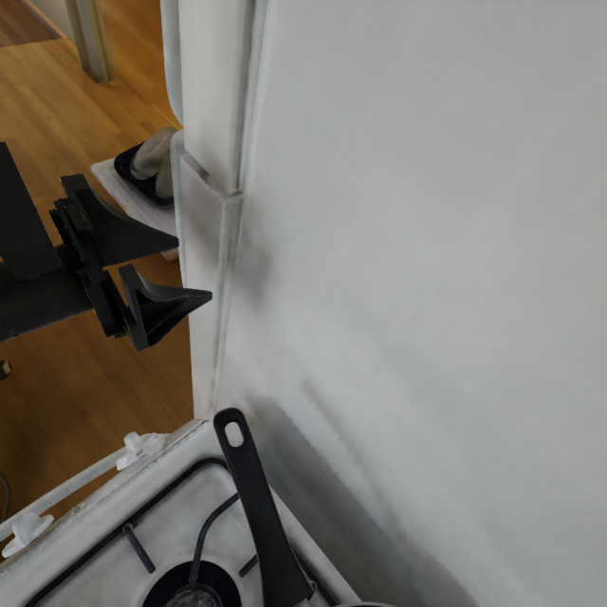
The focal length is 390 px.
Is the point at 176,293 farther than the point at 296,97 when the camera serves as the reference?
Yes

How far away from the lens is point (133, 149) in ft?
5.548

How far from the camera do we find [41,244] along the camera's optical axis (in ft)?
0.718

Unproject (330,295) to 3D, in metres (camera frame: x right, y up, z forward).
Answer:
(0.021, 0.006, 0.303)

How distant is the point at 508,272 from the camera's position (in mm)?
183

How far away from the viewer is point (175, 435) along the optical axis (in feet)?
1.695

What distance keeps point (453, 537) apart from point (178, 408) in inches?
46.54

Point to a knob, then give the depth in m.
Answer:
(132,453), 0.465 m

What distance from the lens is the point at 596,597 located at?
251mm

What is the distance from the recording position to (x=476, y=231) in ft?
0.608

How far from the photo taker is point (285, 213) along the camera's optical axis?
294mm

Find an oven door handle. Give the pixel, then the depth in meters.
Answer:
(66, 487), 0.530 meters

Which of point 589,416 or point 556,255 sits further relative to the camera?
point 589,416

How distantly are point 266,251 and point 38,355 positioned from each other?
1383 millimetres

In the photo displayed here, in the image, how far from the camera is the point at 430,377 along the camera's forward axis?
264mm

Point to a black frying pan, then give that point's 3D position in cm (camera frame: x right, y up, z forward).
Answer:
(272, 559), at (-2.7, -22.0, 33.5)

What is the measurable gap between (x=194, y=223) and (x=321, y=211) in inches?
8.34

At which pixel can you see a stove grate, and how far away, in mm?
(137,546), 368 mm

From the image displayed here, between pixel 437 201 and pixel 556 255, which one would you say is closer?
pixel 556 255

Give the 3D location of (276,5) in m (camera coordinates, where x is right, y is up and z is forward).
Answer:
(-0.014, 0.158, 0.205)

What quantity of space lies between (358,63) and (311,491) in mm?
600
